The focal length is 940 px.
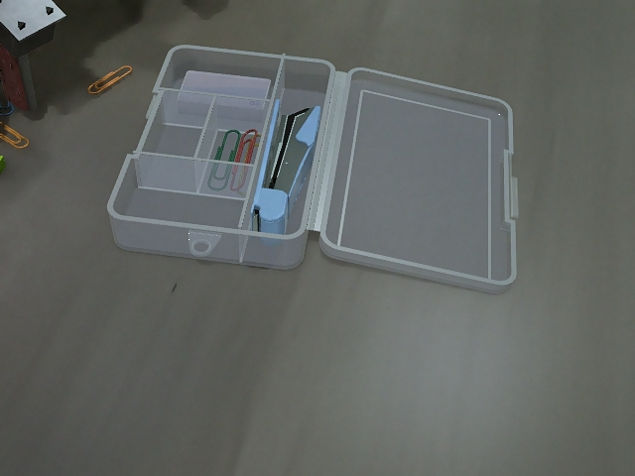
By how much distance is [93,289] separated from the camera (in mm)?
448

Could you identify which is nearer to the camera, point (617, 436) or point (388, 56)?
point (617, 436)

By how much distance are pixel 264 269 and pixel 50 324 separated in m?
0.10

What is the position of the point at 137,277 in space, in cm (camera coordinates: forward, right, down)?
(45.4, -8.7, 1.9)

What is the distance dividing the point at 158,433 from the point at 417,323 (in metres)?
0.13

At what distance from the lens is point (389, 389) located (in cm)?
41.5

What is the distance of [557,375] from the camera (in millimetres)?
424

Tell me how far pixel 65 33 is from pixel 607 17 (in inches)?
13.90

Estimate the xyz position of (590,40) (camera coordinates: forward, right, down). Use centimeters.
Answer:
(60.6, 17.6, -12.8)

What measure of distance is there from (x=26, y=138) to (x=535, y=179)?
28.0 cm

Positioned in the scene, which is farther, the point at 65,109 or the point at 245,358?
the point at 65,109

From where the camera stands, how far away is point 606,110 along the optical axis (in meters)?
0.56

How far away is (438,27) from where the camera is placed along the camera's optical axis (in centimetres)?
60.9

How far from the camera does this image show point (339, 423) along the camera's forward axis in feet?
1.32

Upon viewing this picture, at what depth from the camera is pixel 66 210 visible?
483mm

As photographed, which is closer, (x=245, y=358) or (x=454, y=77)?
(x=245, y=358)

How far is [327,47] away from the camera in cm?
58.9
